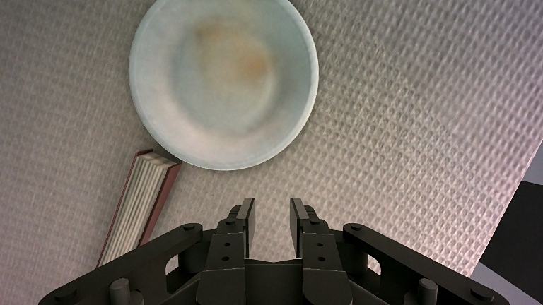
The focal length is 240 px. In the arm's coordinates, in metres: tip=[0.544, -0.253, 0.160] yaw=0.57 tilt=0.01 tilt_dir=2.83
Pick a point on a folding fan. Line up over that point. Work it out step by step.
Folding fan: at (153, 167)
Going straight down, the gripper lands at: (272, 180)
Offset right in the image ≈ -0.108 m
Offset up in the image ≈ 0.019 m
Image right, in the arm's axes = (cos(yaw), sin(yaw)) = (cos(0.57), sin(0.57)) = (0.842, 0.540)
Image up, in the arm's axes = (-sin(yaw), cos(yaw)) = (-0.540, 0.842)
Move = offset right * image right + offset up * image up = -0.108 * (0.842, 0.540) + 0.019 * (-0.540, 0.842) = (-0.101, -0.042) m
Goal = tip + move = (0.544, -0.253) + (-0.101, -0.042) = (0.443, -0.295) m
Distance to move = sqrt((-0.101)^2 + (-0.042)^2) = 0.109 m
Lined up before moving (within 0.02 m)? 0.109 >= 0.02, so no
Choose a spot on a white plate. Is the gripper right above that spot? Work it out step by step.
White plate: at (180, 80)
Going straight down, the gripper lands at: (272, 180)
Offset right in the image ≈ -0.090 m
Offset up in the image ≈ 0.100 m
Image right, in the arm's axes = (cos(yaw), sin(yaw)) = (cos(0.57), sin(0.57)) = (0.842, 0.540)
Image up, in the arm's axes = (-sin(yaw), cos(yaw)) = (-0.540, 0.842)
Move = offset right * image right + offset up * image up = -0.090 * (0.842, 0.540) + 0.100 * (-0.540, 0.842) = (-0.130, 0.036) m
Goal = tip + move = (0.544, -0.253) + (-0.130, 0.036) = (0.414, -0.217) m
Distance to move = sqrt((-0.130)^2 + 0.036^2) = 0.135 m
Lined up (within 0.02 m)? 0.135 >= 0.02, so no
